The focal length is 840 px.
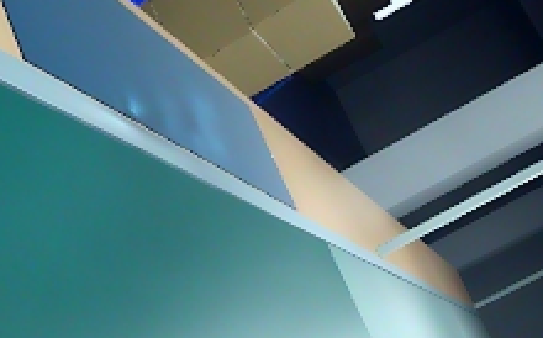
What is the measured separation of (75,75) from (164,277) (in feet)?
1.00

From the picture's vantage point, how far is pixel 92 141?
1133 millimetres

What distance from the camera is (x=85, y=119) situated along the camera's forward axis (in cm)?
112.9

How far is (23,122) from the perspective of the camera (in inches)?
38.59

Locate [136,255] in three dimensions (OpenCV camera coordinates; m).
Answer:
(-0.168, 0.109, 1.074)

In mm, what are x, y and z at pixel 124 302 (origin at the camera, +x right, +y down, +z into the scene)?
(-167, 153, 976)

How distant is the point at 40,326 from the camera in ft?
2.61

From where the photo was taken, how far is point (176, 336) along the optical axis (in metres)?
1.05

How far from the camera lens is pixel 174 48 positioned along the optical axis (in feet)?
5.78

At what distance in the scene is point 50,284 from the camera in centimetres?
84.9

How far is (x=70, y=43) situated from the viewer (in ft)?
4.02

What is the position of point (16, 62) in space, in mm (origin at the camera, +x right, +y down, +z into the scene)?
(-300, -125, 1026)

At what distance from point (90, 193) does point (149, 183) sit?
0.678 ft

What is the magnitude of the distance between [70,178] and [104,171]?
0.11 meters

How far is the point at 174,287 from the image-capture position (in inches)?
44.45
